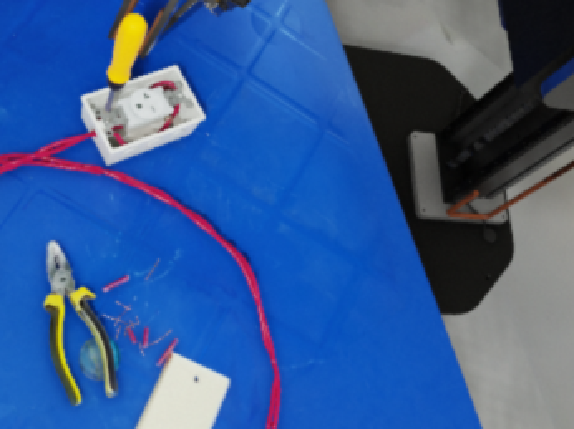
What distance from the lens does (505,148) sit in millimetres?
1405

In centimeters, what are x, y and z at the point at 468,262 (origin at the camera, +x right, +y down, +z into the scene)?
(33.4, 8.8, 153.6)

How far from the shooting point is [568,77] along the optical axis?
2.610 feet

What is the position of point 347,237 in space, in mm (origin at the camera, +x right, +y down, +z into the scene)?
(70, 27, 974)

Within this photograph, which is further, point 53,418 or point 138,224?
point 138,224

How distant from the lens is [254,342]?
893 mm

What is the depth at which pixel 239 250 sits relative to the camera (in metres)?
0.923

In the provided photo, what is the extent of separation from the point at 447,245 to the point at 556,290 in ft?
1.933

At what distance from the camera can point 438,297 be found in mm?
1489

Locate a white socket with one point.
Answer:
(125, 111)

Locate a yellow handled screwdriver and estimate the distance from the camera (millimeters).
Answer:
(125, 43), 723 millimeters

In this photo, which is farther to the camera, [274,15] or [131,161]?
[274,15]

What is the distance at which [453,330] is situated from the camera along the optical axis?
1854mm

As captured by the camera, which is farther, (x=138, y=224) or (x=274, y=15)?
(x=274, y=15)

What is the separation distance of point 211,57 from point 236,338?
1.093 ft

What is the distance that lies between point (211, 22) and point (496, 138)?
0.624 meters

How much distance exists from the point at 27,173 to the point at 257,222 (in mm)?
245

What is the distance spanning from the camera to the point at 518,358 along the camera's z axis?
74.27 inches

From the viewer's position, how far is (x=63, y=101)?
91.2 cm
